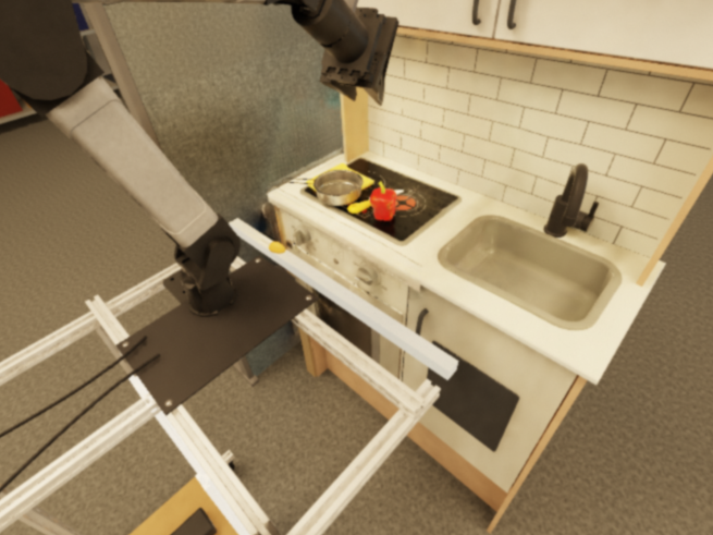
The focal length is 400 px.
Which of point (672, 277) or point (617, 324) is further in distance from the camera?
point (672, 277)

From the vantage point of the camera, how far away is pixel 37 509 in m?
0.681

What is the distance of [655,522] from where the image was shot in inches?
39.26

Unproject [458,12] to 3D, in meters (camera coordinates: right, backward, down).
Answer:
(0.151, -0.591, -0.379)

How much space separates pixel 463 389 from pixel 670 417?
839 millimetres

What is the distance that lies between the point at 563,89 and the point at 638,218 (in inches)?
9.06

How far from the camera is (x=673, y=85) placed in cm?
52.7

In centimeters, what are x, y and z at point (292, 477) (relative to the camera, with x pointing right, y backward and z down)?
(-17.2, -107.6, 55.6)

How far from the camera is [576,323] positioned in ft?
1.859

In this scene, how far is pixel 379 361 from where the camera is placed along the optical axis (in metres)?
0.901

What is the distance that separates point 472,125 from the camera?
0.745m

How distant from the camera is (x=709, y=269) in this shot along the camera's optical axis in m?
1.595

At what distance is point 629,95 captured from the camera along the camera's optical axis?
0.563 metres

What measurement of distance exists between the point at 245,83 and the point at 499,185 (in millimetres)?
579

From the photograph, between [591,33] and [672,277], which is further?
[672,277]

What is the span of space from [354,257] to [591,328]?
1.273 feet

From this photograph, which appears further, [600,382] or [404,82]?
[600,382]

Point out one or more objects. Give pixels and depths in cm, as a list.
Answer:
- silver pot (334, 187): 82.8 cm
- red bell pepper (385, 198): 71.3 cm
